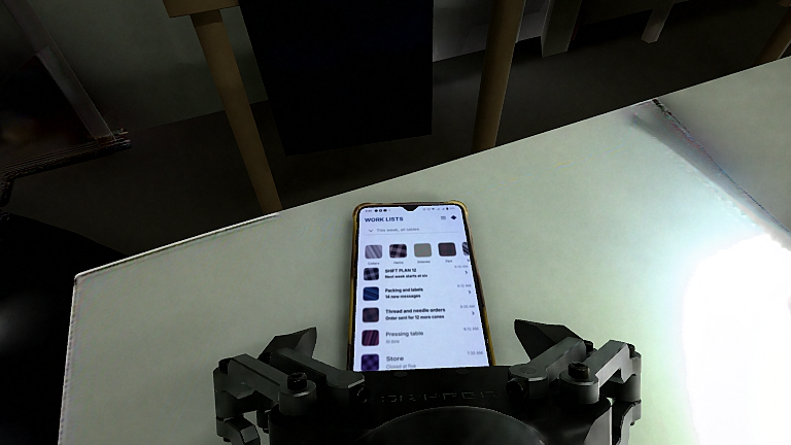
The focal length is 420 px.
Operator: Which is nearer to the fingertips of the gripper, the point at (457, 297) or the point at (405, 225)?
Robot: the point at (457, 297)
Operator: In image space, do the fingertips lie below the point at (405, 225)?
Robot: yes
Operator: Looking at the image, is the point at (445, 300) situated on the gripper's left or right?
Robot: right
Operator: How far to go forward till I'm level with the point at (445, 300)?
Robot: around 0.006 meters
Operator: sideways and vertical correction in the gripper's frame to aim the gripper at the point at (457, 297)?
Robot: right: 0.025 meters, then up: 0.012 meters
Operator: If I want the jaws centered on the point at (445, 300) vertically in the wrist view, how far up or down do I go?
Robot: up: 0.010 meters
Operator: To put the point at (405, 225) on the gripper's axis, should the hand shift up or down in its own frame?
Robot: up
